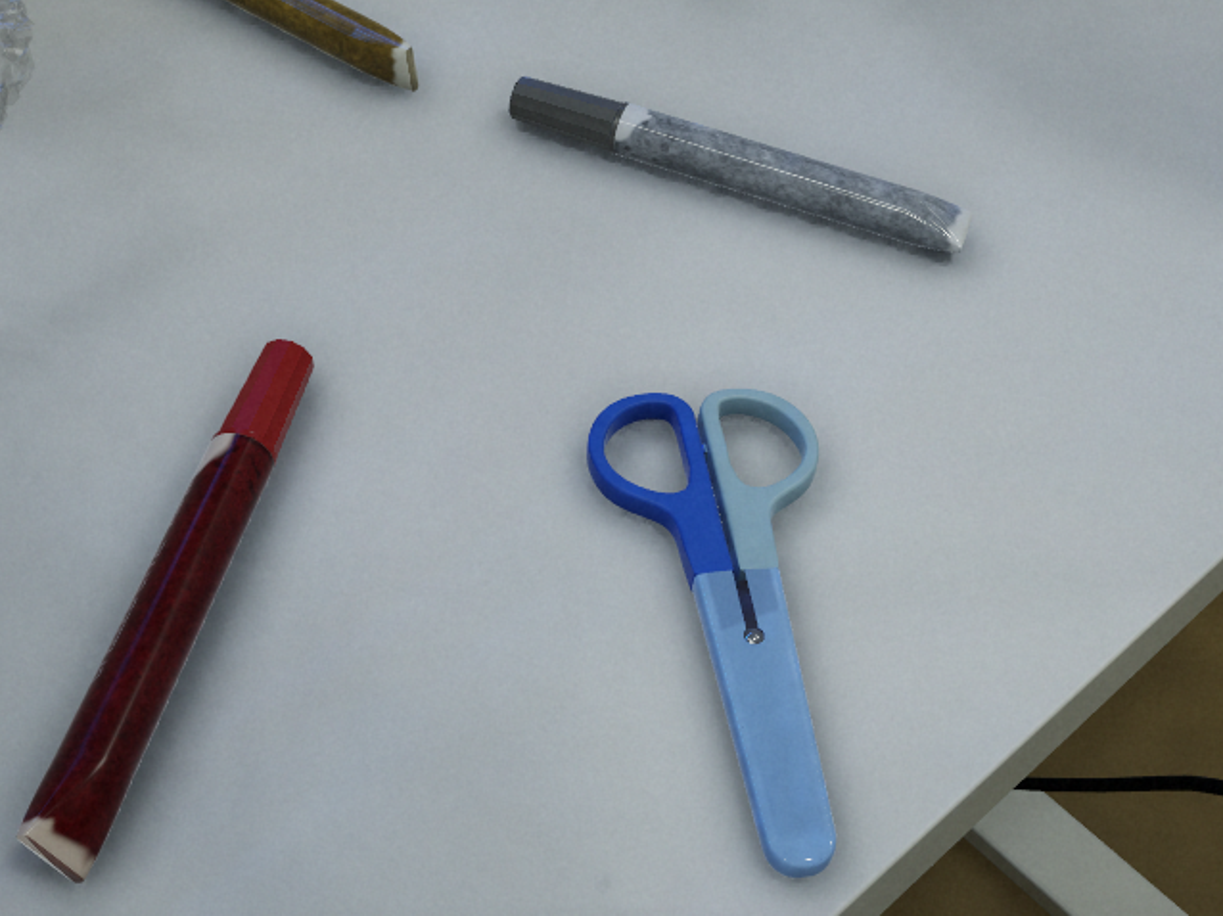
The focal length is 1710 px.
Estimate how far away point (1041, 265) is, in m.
0.46
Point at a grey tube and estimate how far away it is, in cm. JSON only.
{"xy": [850, 190], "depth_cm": 45.4}
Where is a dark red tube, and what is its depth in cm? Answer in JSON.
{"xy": [100, 790], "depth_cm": 30.5}
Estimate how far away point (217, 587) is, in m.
0.34
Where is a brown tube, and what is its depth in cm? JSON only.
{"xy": [326, 35], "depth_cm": 47.8}
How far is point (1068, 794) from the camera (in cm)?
122.3
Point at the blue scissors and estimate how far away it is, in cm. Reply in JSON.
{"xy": [700, 529], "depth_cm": 37.2}
